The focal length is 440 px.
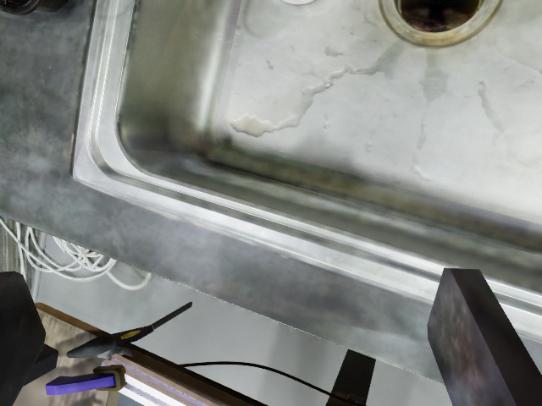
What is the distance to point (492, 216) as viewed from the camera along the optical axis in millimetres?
422

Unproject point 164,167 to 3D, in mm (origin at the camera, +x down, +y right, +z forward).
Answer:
(-36, -105, 438)

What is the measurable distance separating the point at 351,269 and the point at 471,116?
0.206m

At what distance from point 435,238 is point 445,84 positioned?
15.1cm

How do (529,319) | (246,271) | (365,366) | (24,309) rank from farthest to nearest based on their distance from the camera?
(365,366) > (246,271) > (529,319) > (24,309)

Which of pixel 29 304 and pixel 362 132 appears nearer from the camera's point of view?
pixel 29 304

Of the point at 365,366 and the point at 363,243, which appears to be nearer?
the point at 363,243

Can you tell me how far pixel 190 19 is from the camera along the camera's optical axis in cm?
47.1

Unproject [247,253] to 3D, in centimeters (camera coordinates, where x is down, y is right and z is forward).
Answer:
(4.3, -2.0, 37.4)

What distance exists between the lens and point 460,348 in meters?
0.082

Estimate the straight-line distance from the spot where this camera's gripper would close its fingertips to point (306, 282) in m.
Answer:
0.261

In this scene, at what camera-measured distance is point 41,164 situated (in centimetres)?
43.8

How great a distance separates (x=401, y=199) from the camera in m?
0.446

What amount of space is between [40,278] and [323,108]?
1.476 m

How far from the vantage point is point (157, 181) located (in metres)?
0.393

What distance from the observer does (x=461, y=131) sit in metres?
0.428

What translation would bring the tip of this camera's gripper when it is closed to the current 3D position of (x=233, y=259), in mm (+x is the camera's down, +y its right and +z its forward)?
(34, -25, 273)

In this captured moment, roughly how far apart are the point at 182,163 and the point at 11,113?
0.573 feet

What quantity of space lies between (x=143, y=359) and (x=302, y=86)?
1.211 feet

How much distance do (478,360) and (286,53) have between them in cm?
44.4

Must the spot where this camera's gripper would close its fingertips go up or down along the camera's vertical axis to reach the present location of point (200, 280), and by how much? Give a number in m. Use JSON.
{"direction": "down", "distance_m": 0.054}

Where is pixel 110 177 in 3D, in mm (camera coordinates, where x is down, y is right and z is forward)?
(-24, -147, 404)

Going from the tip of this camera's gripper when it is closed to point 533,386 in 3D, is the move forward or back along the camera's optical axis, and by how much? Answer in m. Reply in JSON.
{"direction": "back", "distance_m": 0.040}

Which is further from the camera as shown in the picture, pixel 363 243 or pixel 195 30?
pixel 195 30

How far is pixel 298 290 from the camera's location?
14.26 inches

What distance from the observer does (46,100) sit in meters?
0.428

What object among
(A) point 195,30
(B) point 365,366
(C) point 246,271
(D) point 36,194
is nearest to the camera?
(C) point 246,271
